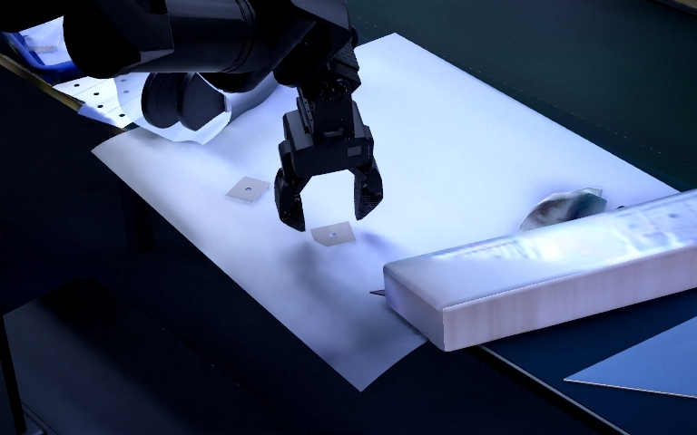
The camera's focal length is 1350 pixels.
Q1. How far does the small flat tag @ (343, 231) sit from the white dotted sheet @ (108, 116)? Round it. Answer in a sentence.
A1. As the crow flies, the white dotted sheet @ (108, 116) to the small flat tag @ (343, 231) is 42cm.

Q2. What's the depth of the blue plastic tray @ (62, 70) in this frame? Round it. Answer in a sentence.
A2. From where the picture was taken, the blue plastic tray @ (62, 70) is about 180cm away.

Q3. How far do you reckon the surface at (250, 404) is from the blue plastic tray @ (62, 70)? Round it. Answer in a sentence.
A3. The distance from the surface at (250, 404) to the blue plastic tray @ (62, 70) is 53cm.

Q4. Compute the depth of the surface at (250, 404) in camera coordinates. Round it. Answer in a sentence.
A4. Along the camera's viewing axis, the surface at (250, 404) is 189cm out.

Q5. Okay, the white dotted sheet @ (108, 116) versus the small flat tag @ (343, 231): which one's closer to the camera? Answer in a sentence.
A5. Of the white dotted sheet @ (108, 116) and the small flat tag @ (343, 231), the camera is closer to the small flat tag.

Q6. Is the surface at (178, 226) nearer than 300cm to the camera or not? Return a boolean.
A6. True

Q7. whether the surface at (220, 84) is farther from the viewer than the surface at (136, 355)
Return a boolean.
A7. False

Q8. distance from the surface at (168, 50) to the surface at (220, 84)? Round it. Answer in a sentence.
A8. The actual distance between the surface at (168, 50) and the surface at (220, 84) is close to 20cm.

